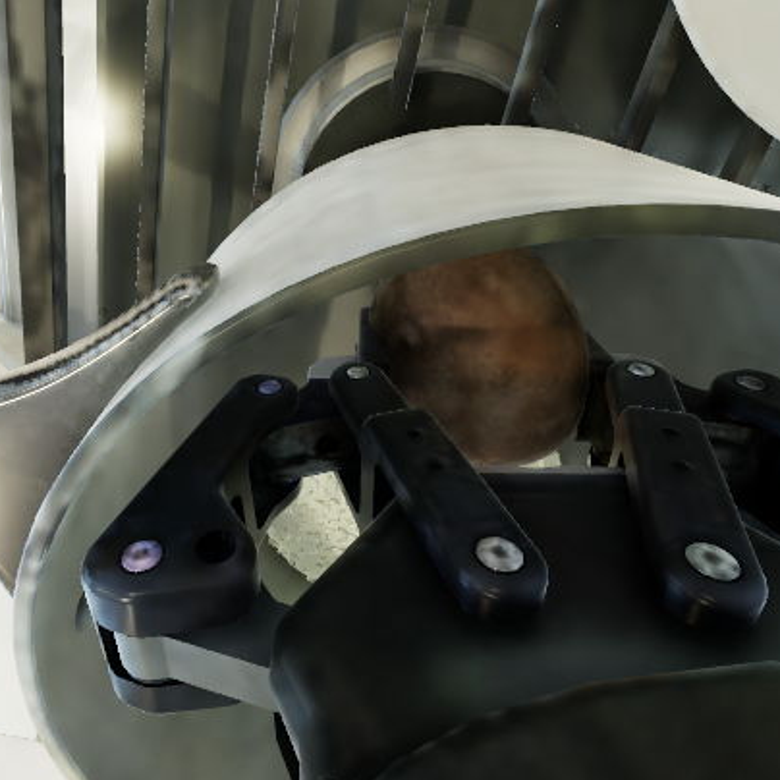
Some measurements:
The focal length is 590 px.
The hob grate at <33, 74>, left or right of the fingertips, and how much? Left 12.4 cm
How far forward along the tool axis does the hob grate at <33, 74> sit relative to the gripper's fingertips? About 2.5 cm
